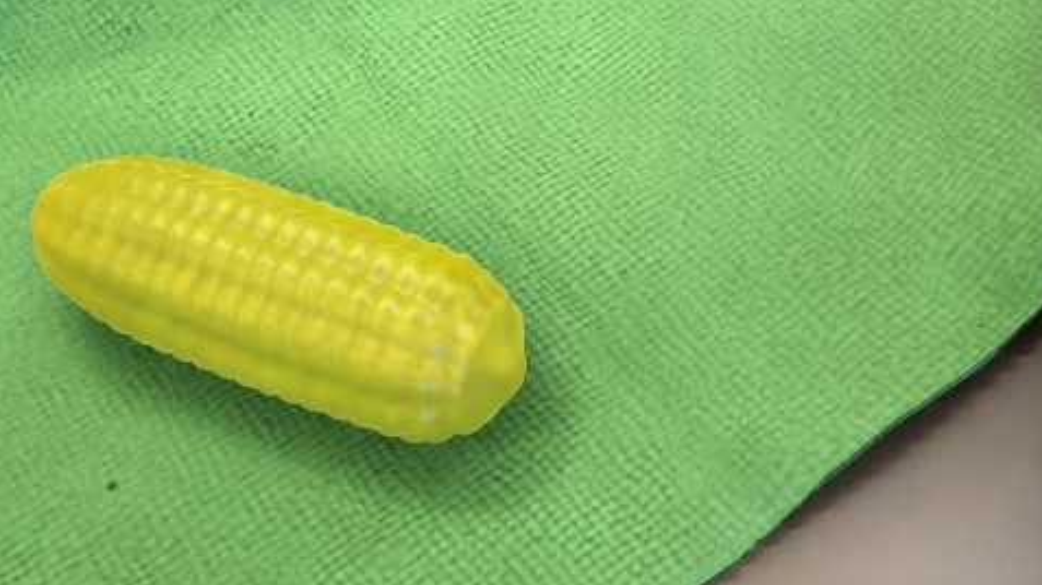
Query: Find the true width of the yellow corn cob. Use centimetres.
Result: roughly 3.2 cm
